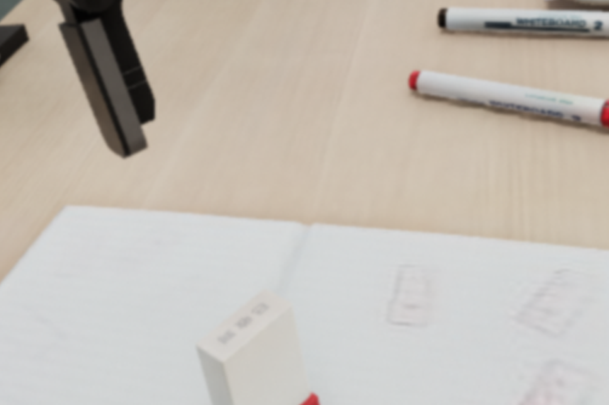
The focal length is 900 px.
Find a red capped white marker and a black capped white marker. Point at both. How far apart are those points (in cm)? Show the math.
Red capped white marker: at (472, 92), depth ≈ 52.2 cm
Black capped white marker: at (587, 28), depth ≈ 56.3 cm
Difference across the image ≈ 9.4 cm
Depth difference = 56.3 - 52.2 = 4.1 cm
Straight-line distance = sqrt(difference across the image^2 + depth difference^2) = sqrt(9.4^2 + 4.1^2) = 10.3 cm
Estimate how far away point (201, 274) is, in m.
0.44
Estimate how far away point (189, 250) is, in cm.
45.6
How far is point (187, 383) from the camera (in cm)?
37.7
